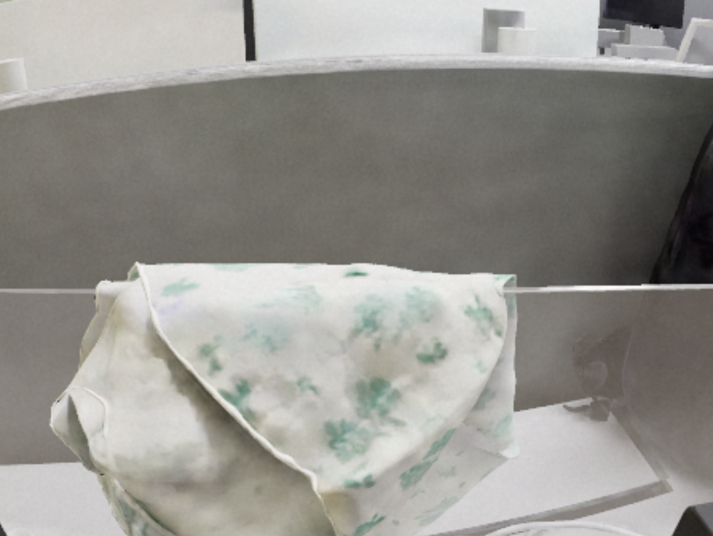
Prompt: I'm trying to figure out if pixel (311, 72) or pixel (243, 530) is closer to the camera. Which?
Response: Pixel (243, 530).

Prompt: I'm trying to figure out if pixel (276, 201) or pixel (265, 313) is closer to the camera. Which?
Response: Pixel (265, 313).

Prompt: I'm trying to figure out if the green patterned cloth near (182, 372) or pixel (557, 260) is closer to the camera. Which?
Response: The green patterned cloth near (182, 372).

Prompt: I'm trying to figure out if pixel (11, 233) or pixel (350, 295) is closer to the camera. Which?
Response: Pixel (350, 295).

Prompt: Using depth, how far is the green patterned cloth near (182, 372) from pixel (11, 233)? I need it in meters. Round it.
Response: Approx. 0.45 metres.

